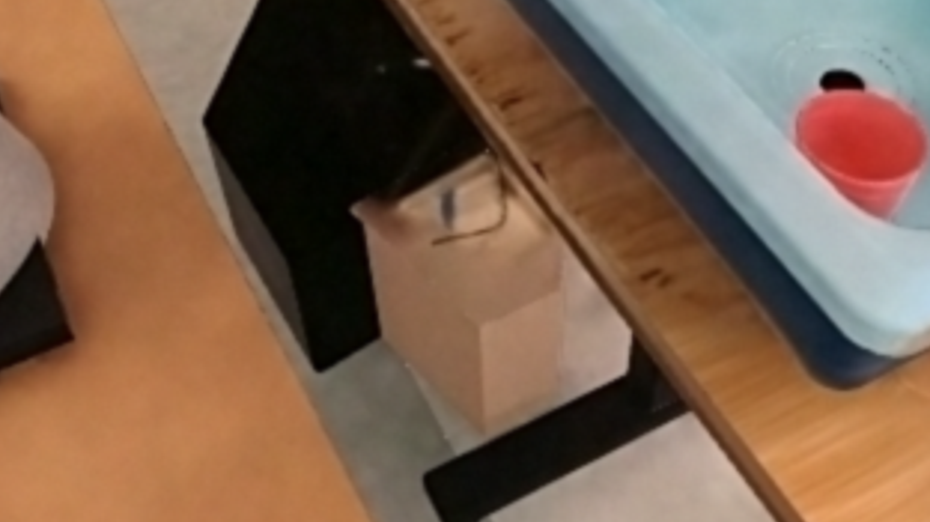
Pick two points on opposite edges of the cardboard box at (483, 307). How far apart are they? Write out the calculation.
True size ≈ 27.9 cm
Edges: (408, 173), (542, 411)
Apparent size = sqrt((542 - 408)^2 + (411 - 173)^2) = 273 px
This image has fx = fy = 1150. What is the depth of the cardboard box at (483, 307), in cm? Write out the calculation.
Distance = focal length * true size / apparent size = 1150 * 27.9 / 273 = 117.5 cm
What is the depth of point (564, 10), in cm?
43.0
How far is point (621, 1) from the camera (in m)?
0.42
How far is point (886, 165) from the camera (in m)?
0.41
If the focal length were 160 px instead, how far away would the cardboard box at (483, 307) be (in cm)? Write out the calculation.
Distance = focal length * true size / apparent size = 160 * 27.9 / 273 = 16.4 cm
